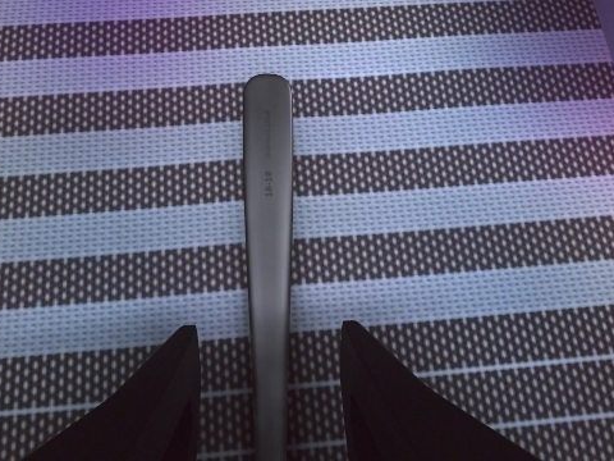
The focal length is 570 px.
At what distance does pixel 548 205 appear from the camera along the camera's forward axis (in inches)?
5.82

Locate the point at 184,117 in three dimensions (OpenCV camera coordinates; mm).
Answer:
(-32, -30, 149)

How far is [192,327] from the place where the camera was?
0.359ft

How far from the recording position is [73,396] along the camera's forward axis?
126 mm

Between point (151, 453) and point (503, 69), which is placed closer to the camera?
point (151, 453)

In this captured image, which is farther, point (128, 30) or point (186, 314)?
point (128, 30)

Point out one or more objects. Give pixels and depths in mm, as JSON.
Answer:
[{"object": "silver fork", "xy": [270, 153], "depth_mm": 144}]

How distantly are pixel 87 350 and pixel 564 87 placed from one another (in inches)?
5.60

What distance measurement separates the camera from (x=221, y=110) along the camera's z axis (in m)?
0.150

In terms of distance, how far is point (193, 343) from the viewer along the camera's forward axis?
10.8cm

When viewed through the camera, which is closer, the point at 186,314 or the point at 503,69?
the point at 186,314

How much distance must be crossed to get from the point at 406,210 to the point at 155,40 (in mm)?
83

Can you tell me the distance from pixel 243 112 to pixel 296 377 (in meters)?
0.069

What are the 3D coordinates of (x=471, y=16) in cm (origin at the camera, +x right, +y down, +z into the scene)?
(4.7, -6.2, 16.5)

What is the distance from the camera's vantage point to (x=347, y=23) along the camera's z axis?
16.2 cm

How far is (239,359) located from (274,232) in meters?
0.031

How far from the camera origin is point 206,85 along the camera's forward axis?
15.2 centimetres

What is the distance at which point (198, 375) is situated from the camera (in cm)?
11.4
